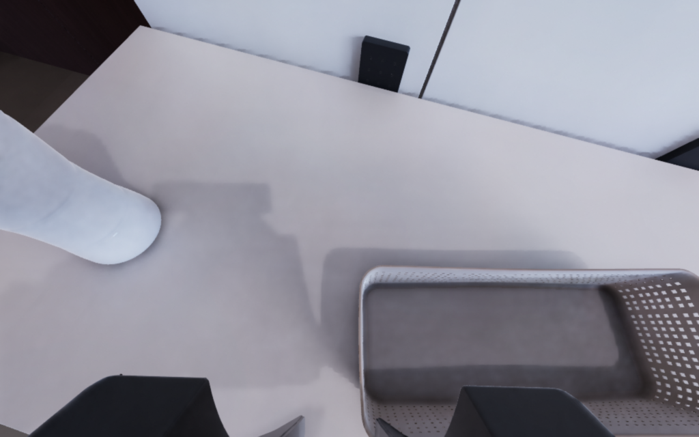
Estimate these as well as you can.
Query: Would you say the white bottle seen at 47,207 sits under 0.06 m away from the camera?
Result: no
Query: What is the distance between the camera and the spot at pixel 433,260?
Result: 0.229 m
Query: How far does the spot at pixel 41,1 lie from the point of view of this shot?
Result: 0.927 m
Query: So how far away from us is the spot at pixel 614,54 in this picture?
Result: 0.222 m
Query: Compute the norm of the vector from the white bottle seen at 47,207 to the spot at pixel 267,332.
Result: 0.158 m
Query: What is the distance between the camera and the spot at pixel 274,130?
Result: 0.273 m
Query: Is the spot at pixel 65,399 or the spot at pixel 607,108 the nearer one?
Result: the spot at pixel 65,399
